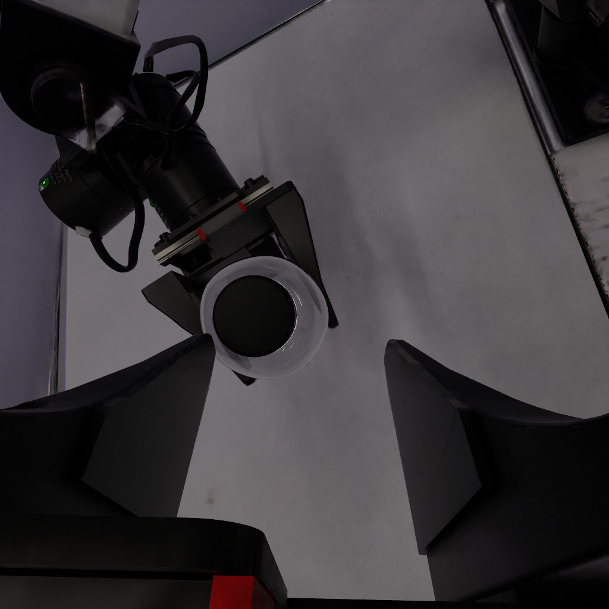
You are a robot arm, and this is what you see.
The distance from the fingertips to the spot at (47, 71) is seventeen centimetres.
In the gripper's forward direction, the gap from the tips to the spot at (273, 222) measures ten centimetres.
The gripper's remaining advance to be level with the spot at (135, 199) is twelve centimetres.
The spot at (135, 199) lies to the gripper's left.
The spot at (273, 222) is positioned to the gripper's left.
